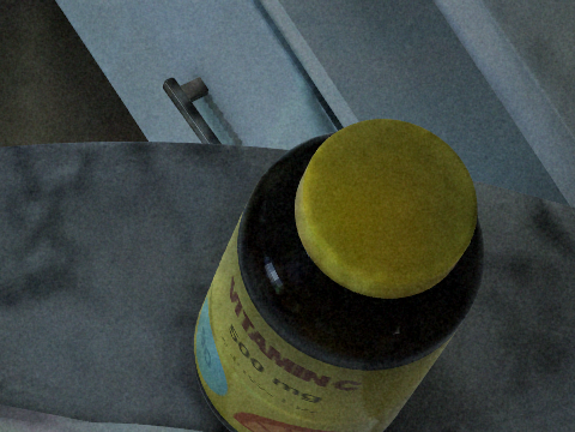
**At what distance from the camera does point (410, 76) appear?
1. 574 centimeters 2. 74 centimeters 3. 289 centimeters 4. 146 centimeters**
4. 146 centimeters

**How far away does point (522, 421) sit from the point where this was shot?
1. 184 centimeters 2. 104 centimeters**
2. 104 centimeters

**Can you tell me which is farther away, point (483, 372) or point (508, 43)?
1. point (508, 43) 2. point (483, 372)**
1. point (508, 43)

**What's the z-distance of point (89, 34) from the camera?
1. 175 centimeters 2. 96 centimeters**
1. 175 centimeters

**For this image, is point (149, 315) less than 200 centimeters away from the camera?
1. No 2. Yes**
2. Yes

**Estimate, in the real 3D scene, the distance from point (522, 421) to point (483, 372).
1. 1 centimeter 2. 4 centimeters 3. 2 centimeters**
3. 2 centimeters

